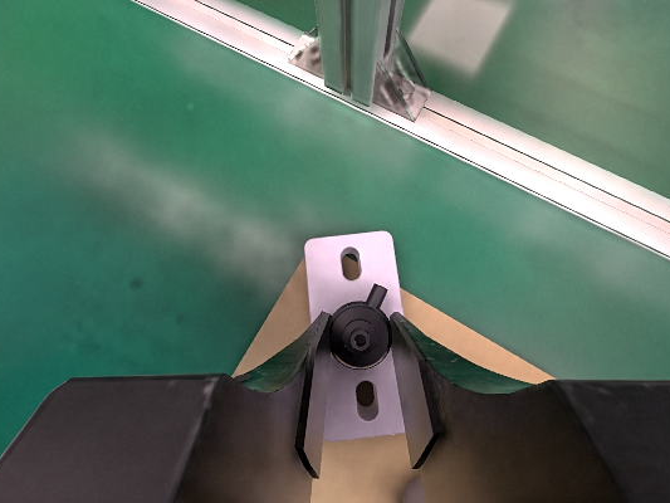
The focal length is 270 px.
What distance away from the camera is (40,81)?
8.91 inches

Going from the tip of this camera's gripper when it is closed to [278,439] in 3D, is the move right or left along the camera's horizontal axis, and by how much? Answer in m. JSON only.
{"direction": "left", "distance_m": 0.025}

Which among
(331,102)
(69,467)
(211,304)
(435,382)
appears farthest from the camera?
(331,102)

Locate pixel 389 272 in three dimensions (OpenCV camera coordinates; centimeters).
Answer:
(3.3, 1.2, 16.0)

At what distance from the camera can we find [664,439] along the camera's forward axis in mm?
25

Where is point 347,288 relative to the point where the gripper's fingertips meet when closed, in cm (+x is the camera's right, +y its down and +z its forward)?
(-0.5, -0.9, 2.0)

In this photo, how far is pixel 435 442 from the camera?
7.7cm

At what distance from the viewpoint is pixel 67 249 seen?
0.651 ft

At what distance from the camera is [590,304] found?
0.563 ft

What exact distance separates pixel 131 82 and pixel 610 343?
399 mm

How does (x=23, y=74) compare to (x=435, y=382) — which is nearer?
(x=435, y=382)

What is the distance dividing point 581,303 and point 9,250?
40.0 cm

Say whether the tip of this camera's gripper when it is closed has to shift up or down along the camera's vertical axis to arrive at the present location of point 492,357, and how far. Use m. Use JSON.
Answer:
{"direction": "down", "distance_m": 0.037}

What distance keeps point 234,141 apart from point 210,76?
0.207 ft

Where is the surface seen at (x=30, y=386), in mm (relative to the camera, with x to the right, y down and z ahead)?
(-198, 88, 182)

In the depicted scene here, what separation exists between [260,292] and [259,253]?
0.027 metres

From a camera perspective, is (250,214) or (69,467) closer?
(69,467)

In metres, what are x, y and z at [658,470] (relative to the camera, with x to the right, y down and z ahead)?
(0.030, 0.020, 0.024)

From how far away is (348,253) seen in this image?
0.187 metres

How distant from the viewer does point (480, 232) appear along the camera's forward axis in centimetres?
18.4

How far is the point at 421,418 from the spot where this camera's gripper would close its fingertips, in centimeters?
6.3

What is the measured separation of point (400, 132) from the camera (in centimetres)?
20.2

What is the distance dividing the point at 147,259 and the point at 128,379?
0.635ft

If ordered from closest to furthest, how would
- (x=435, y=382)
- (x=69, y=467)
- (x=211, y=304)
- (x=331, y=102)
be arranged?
(x=69, y=467)
(x=435, y=382)
(x=211, y=304)
(x=331, y=102)

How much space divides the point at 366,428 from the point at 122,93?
30.0cm

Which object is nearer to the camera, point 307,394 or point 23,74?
point 307,394

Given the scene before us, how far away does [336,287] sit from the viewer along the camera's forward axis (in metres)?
0.159
